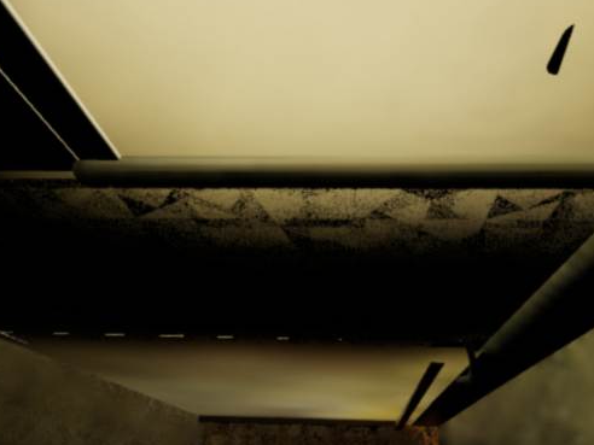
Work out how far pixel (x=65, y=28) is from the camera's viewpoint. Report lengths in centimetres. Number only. 15.4
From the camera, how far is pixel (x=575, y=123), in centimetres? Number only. 17.0
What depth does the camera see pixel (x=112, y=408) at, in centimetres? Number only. 82.4
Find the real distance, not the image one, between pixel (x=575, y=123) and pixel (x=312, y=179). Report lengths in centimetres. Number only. 11.9
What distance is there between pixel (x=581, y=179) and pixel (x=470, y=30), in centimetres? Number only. 10.0
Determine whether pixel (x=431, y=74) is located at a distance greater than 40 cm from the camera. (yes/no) No.
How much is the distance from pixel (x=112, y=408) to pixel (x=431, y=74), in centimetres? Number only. 86.8
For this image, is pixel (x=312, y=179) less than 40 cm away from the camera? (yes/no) Yes.
